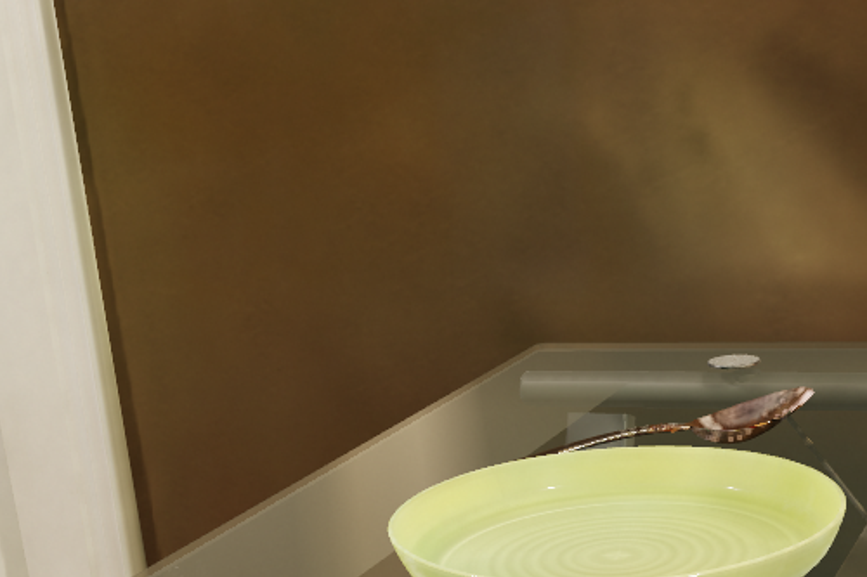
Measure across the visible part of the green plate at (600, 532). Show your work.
True size ≈ 18.5 cm
Edges: (388, 537), (835, 537)
Apparent size = 835 - 388 = 447 px
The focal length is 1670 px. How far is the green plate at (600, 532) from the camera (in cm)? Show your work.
Distance from the camera = focal length · true size / apparent size = 1670 · 18.5 / 447 = 69.1 cm
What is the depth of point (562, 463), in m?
0.78
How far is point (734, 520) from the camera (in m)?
0.72
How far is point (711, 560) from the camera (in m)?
0.68
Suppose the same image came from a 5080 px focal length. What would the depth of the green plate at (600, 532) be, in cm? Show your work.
Distance from the camera = focal length · true size / apparent size = 5080 · 18.5 / 447 = 210.2 cm
